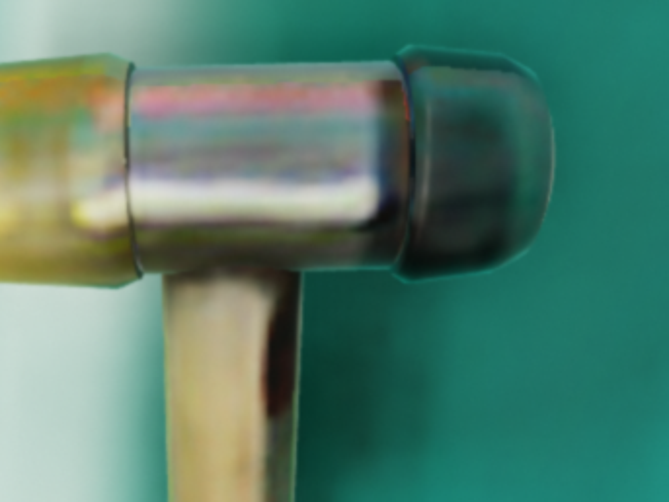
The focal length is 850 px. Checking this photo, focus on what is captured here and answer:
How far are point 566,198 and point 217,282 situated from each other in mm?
67

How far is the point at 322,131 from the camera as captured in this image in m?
0.08

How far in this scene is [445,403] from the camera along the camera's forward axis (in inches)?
5.55

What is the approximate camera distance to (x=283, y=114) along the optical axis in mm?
84

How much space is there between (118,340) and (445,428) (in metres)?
0.06

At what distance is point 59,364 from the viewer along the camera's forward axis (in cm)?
13.2

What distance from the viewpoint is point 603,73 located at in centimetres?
13.2

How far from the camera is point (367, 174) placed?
0.08m

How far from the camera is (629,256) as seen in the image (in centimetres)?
13.9

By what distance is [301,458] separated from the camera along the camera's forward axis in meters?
0.14

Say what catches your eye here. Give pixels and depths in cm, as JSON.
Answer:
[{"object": "hammer", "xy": [119, 188], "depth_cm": 8.1}]

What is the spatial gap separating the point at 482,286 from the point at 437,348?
12mm

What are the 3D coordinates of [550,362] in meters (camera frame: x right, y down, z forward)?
(0.034, 0.018, 0.141)

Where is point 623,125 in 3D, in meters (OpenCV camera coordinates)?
(0.042, -0.018, 0.134)

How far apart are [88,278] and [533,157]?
4.6 cm
